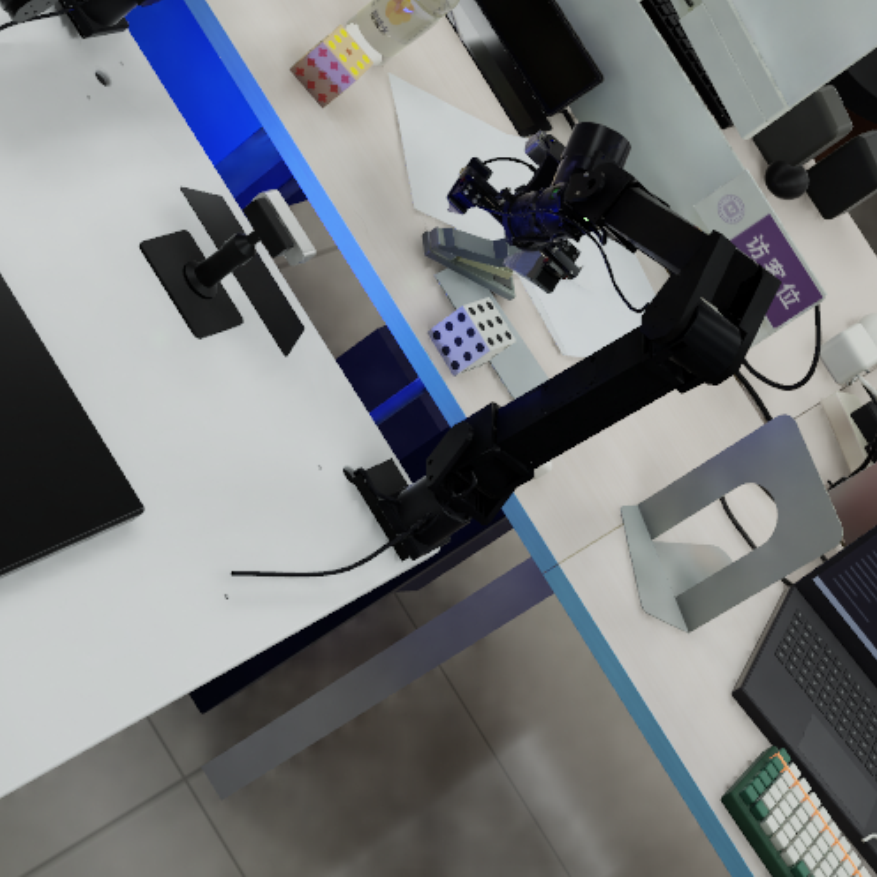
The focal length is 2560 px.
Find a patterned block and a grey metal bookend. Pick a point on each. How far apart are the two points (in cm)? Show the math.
Patterned block: at (333, 64), depth ≈ 278.3 cm
Grey metal bookend: at (770, 455), depth ≈ 275.3 cm
Offset across the image ≈ 63.4 cm
Depth offset = 278.3 − 275.3 = 3.0 cm
Total distance = √(offset across the image² + depth offset²) = √(63.4² + 3.0²) = 63.5 cm
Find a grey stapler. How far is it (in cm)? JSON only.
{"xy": [490, 262], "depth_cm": 282.2}
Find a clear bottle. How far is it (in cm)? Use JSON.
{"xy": [381, 27], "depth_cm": 289.4}
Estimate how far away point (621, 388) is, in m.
2.35
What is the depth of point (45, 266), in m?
2.31
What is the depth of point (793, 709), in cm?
284.2
